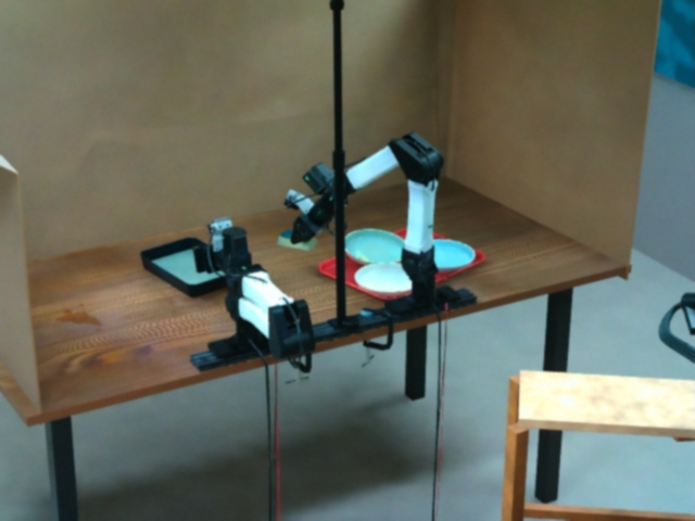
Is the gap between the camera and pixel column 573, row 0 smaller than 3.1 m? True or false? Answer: false
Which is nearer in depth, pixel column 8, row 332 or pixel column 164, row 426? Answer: pixel column 8, row 332
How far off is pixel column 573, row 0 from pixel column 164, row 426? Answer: ~1.85 m
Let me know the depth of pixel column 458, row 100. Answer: ~4.90 m
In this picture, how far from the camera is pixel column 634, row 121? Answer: ~4.30 m
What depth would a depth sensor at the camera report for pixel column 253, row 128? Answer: ~4.64 m
